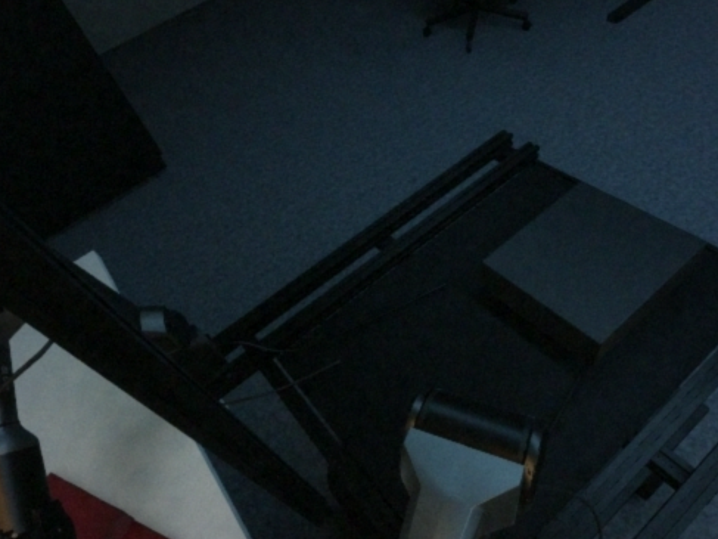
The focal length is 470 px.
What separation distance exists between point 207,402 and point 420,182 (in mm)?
1922

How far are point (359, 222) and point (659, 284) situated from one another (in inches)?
58.85

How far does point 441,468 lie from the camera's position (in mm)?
295

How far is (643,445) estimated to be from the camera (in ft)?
1.96

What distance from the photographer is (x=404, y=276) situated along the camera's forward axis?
0.89 metres

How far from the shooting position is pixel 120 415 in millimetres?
821

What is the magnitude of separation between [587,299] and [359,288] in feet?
1.30

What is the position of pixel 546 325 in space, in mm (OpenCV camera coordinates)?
(300, 90, 736)

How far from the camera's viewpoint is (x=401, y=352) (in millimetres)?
790

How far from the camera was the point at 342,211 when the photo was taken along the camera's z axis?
2163 millimetres

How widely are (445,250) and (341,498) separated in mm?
706

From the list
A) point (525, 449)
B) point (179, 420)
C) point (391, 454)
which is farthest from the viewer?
point (391, 454)

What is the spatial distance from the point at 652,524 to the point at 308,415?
0.49 m

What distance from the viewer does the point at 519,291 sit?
2.433 ft

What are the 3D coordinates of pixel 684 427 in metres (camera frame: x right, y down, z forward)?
(0.760, 0.367, 1.048)

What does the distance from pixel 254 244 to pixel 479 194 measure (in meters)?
1.39

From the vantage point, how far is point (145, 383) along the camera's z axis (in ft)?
1.06

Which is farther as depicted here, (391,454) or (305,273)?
(305,273)

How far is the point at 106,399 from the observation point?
0.85 metres

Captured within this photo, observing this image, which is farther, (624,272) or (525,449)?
(624,272)

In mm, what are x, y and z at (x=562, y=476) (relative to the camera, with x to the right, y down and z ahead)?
(278, 281, 613)

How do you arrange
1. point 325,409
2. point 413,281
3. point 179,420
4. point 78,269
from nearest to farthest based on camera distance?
point 179,420, point 78,269, point 325,409, point 413,281
